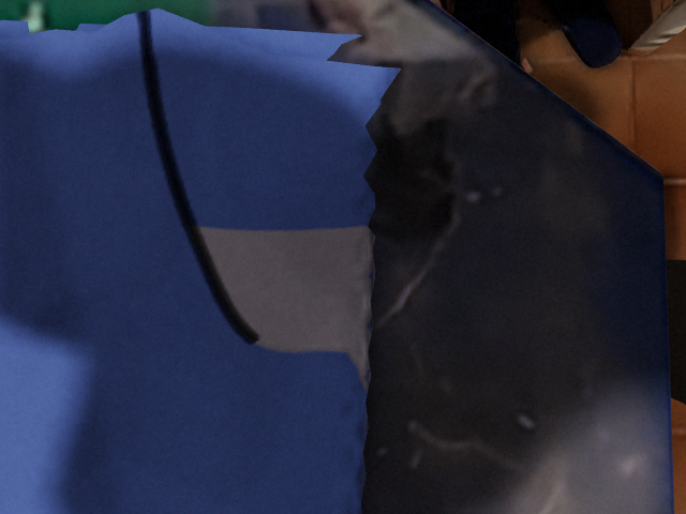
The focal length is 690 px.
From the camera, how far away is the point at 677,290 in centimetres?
69.9

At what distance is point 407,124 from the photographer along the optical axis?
299mm

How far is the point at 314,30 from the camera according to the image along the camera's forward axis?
0.976 feet

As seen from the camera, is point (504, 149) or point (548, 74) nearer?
point (504, 149)

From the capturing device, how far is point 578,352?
0.987ft

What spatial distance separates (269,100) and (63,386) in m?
0.149

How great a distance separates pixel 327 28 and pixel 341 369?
0.483 ft

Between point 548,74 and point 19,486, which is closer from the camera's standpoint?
point 19,486

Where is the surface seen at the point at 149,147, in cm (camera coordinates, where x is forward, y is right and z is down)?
(29.1, -8.2, -4.6)

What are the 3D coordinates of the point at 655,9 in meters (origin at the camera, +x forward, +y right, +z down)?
(1.125, 0.510, -0.405)

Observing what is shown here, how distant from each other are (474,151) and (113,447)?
0.656 ft

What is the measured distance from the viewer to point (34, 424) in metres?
0.289

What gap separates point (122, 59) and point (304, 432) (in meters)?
0.176

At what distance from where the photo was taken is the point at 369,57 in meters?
0.298

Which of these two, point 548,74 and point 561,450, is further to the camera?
point 548,74

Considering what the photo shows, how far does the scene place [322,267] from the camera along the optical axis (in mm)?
295

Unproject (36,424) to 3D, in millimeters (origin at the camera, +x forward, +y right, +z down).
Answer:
(289, -128, 70)

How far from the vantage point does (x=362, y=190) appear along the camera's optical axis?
29.8 centimetres

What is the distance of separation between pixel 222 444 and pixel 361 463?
2.36 inches

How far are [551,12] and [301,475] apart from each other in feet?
3.372

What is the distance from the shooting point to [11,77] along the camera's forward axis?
292 millimetres
